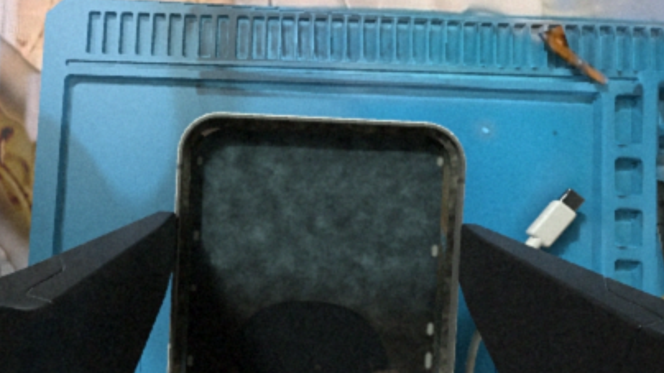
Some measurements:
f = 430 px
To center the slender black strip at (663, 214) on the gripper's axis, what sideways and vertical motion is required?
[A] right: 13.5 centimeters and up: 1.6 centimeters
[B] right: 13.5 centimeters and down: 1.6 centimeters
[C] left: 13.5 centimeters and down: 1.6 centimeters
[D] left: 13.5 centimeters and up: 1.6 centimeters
B
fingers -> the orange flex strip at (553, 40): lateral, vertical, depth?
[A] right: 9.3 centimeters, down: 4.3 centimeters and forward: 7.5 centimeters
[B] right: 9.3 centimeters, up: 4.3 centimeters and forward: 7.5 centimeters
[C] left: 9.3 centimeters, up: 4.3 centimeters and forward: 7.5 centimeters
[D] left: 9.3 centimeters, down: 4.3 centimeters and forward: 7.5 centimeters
B
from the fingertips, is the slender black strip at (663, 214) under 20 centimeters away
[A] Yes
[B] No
A
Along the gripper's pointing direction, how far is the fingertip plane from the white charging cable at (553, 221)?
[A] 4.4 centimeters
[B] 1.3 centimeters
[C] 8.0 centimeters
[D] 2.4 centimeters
A
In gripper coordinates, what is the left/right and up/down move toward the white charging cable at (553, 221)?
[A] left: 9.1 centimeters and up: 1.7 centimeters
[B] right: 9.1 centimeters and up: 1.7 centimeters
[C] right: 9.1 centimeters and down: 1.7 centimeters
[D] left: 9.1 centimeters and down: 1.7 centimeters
C
